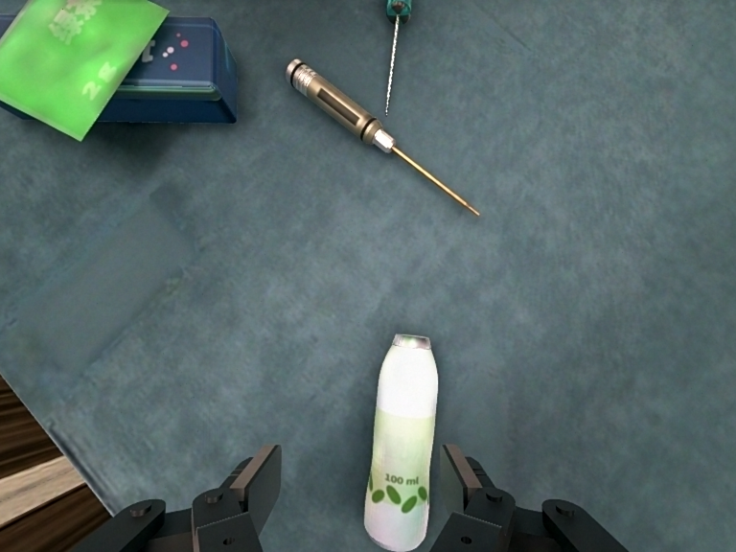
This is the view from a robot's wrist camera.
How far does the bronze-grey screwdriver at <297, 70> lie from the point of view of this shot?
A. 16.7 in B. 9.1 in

B. 9.1 in

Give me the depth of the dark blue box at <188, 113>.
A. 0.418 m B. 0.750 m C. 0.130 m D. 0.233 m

D. 0.233 m

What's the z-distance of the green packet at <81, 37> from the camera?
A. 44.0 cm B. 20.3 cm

B. 20.3 cm

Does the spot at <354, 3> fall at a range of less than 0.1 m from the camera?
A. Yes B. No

B. No

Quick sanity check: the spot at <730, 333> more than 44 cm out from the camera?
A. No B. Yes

A. No

